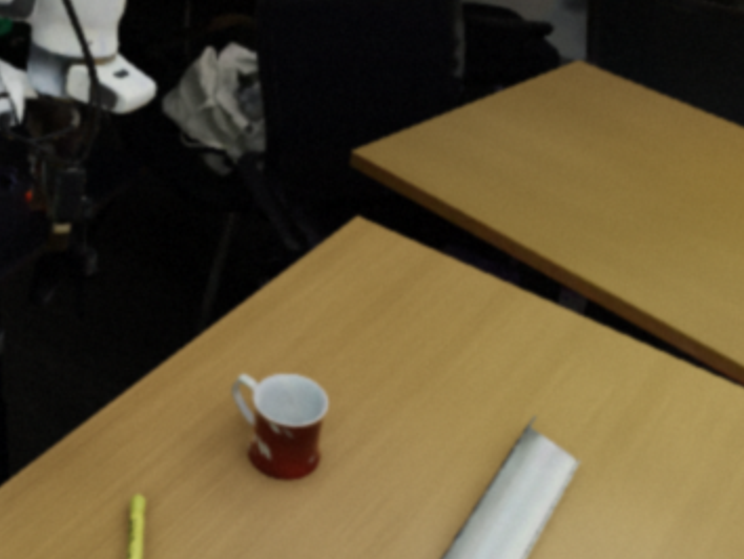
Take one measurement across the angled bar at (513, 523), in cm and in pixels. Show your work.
Real size ~ 8.8 cm
Endpoints: (477, 500), (538, 539)
Size in pixels = sqrt((538 - 477)**2 + (539 - 500)**2) = 72 px
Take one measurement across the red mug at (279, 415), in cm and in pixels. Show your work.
Real size ~ 12.5 cm
Endpoints: (279, 374), (279, 479)
Size in pixels = 479 - 374 = 105 px
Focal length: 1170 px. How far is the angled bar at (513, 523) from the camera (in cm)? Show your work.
Depth = focal length * real size / size in pixels = 1170 * 8.8 / 72 = 143.0 cm
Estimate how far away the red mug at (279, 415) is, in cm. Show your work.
Depth = focal length * real size / size in pixels = 1170 * 12.5 / 105 = 139.3 cm
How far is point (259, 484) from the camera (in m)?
1.43
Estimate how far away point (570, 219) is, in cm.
202.2
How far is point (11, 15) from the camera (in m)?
1.17
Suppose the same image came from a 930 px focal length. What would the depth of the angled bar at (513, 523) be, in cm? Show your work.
Depth = focal length * real size / size in pixels = 930 * 8.8 / 72 = 113.7 cm
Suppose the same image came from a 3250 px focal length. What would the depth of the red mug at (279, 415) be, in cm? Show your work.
Depth = focal length * real size / size in pixels = 3250 * 12.5 / 105 = 386.9 cm
